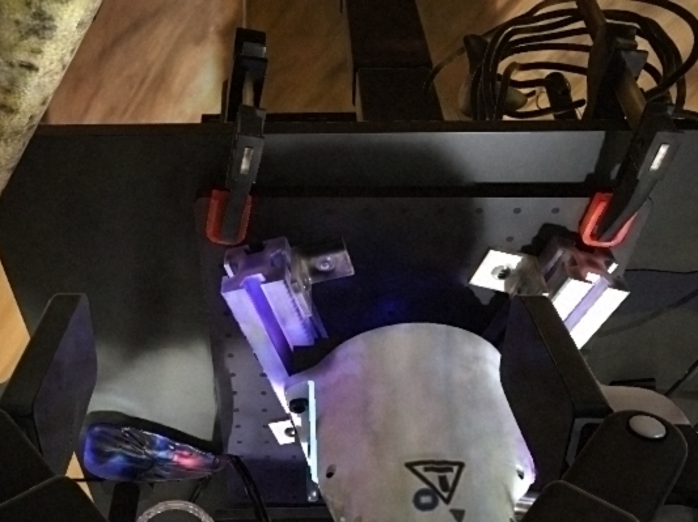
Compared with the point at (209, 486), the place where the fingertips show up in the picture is higher.
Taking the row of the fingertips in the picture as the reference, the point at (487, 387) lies below it.
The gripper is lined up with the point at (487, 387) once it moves 0.14 m right and 0.22 m down.
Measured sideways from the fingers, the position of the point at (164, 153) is 0.08 m left.
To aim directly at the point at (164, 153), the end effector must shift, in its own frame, down.
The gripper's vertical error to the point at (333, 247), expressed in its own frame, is 0.15 m down.
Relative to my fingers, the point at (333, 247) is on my right.
